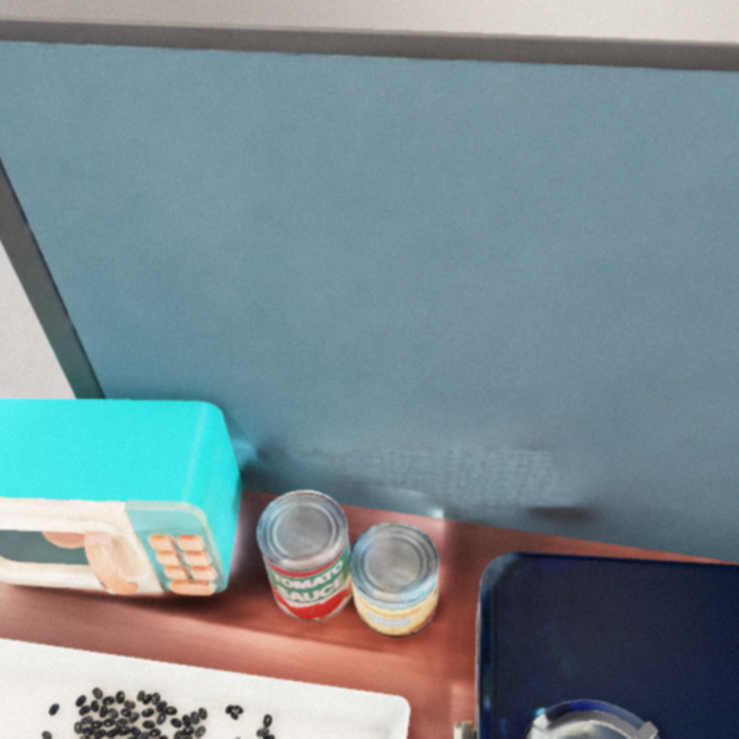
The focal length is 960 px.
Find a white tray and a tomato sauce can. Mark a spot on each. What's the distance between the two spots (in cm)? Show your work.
White tray: pixel (26, 678), depth ≈ 72.1 cm
Tomato sauce can: pixel (297, 549), depth ≈ 67.6 cm
Difference across the image ≈ 22.8 cm
Depth difference = 72.1 - 67.6 = 4.5 cm
Distance = √(difference across the image² + depth difference²) = √(22.8² + 4.5²) = 23.2 cm
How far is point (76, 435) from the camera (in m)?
0.699
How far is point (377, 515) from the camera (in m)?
0.778
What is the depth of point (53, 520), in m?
0.671
